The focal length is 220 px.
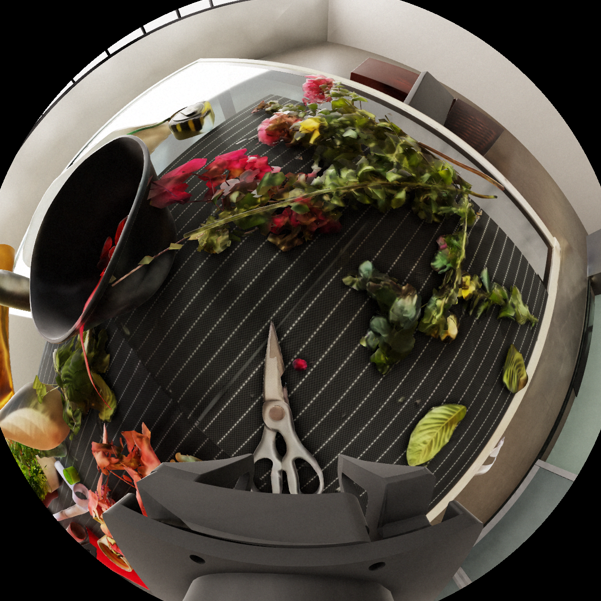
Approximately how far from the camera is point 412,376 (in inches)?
7.78

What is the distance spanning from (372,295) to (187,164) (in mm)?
209

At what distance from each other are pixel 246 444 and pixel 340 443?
0.095m

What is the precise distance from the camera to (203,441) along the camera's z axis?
190mm

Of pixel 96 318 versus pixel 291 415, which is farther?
pixel 291 415

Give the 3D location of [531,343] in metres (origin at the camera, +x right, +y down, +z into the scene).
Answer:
(0.332, 0.058, 0.192)

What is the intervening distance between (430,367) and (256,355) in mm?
180

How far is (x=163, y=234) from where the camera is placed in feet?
0.549

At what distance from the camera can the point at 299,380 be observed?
0.201 meters

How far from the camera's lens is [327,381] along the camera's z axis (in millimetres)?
200

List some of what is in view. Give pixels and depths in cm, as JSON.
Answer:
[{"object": "grey green sprig", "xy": [404, 299], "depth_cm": 17.4}, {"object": "grey scissors", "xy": [275, 368], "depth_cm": 19.6}, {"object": "light green leaf", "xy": [439, 429], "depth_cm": 18.0}]

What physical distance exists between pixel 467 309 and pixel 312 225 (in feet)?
0.647

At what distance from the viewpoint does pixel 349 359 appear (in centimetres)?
20.3

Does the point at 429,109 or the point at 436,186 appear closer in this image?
the point at 436,186

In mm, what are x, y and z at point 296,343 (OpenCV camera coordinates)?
(-4, 41, 207)

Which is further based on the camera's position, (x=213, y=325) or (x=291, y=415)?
(x=213, y=325)

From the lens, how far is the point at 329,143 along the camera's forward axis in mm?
223

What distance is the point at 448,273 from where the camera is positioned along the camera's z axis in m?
0.212
